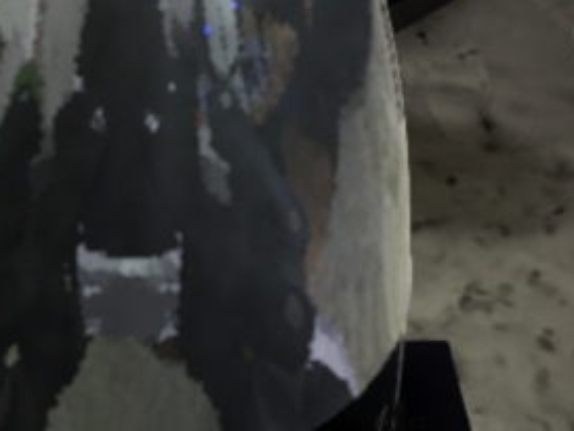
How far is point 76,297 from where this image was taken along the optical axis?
0.15 meters

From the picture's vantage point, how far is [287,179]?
0.15m

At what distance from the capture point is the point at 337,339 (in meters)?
0.16

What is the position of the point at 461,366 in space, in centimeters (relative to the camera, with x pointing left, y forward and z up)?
(-3.1, 33.2, -2.7)

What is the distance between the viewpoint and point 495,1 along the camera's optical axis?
1.334ft

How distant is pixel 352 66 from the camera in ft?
0.49

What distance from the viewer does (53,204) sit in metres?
0.14

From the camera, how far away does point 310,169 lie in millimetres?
149

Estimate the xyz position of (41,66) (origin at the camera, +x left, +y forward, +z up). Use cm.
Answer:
(1.8, 13.8, 1.1)

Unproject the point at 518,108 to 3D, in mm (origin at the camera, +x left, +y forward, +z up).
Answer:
(-47, 382, 22)

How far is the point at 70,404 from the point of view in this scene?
0.16m

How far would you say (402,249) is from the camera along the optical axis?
0.555 ft
